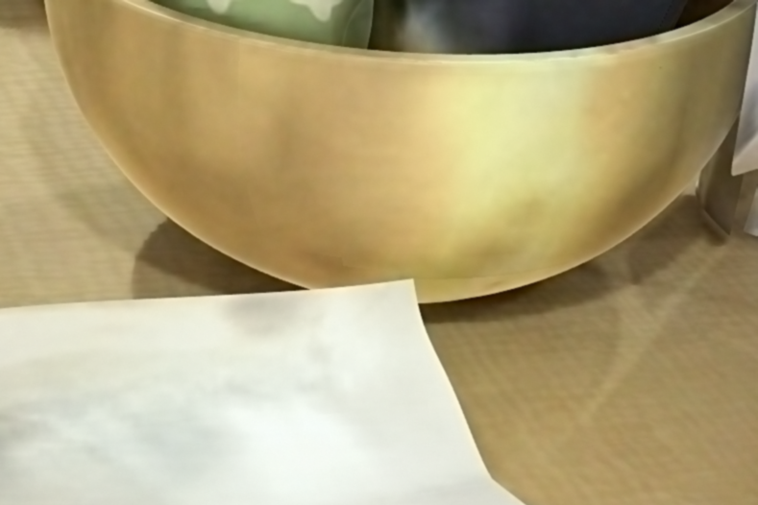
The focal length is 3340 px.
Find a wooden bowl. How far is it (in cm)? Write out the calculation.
Location: (276, 164)
Endpoints: (106, 151), (715, 151)
Size in the image = 715 - 106 = 609 px
True size ≈ 22.3 cm
Distance = focal length × true size / size in the image = 3340 × 22.3 / 609 = 122.3 cm
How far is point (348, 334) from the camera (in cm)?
114.1
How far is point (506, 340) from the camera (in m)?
1.244
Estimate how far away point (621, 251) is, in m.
1.325
